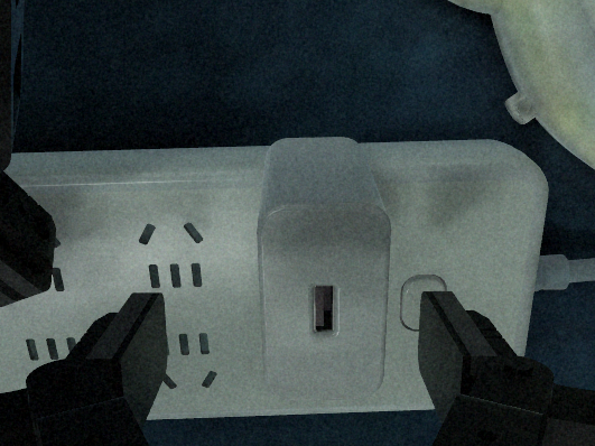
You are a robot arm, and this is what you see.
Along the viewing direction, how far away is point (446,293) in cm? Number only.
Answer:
14.6
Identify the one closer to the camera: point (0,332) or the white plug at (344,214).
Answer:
white plug at (344,214)
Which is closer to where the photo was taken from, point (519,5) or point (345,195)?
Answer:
point (345,195)
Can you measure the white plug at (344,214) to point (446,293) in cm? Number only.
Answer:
3.8
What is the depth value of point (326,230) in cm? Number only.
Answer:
12.7
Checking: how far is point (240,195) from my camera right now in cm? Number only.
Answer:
17.8
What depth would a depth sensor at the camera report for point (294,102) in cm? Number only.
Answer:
19.6
